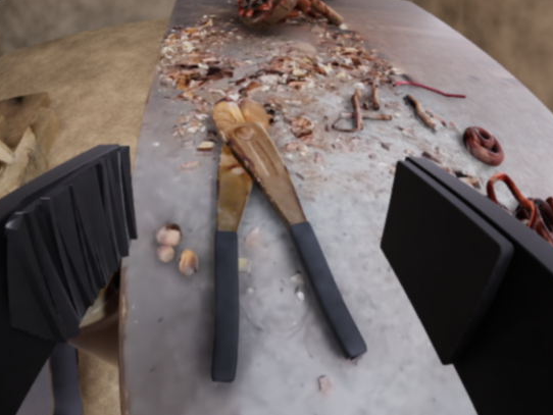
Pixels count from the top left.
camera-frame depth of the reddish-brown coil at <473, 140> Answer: 239 millimetres.
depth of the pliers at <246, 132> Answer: 210 millimetres.
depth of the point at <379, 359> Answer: 140 millimetres.
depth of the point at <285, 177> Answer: 193 millimetres.
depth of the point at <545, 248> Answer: 36 millimetres.
